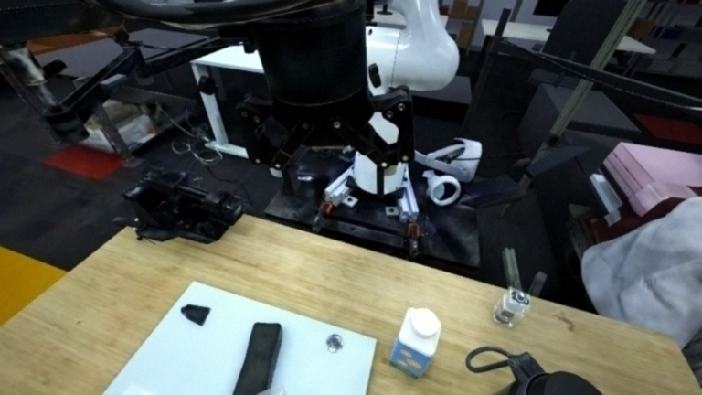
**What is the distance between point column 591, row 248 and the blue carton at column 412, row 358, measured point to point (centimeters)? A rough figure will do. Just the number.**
71

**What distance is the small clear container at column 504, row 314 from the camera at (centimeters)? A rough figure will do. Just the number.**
51

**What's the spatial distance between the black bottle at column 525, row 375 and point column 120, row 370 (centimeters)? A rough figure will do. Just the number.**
60

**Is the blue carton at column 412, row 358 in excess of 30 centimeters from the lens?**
yes

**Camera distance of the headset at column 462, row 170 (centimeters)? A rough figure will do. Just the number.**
84

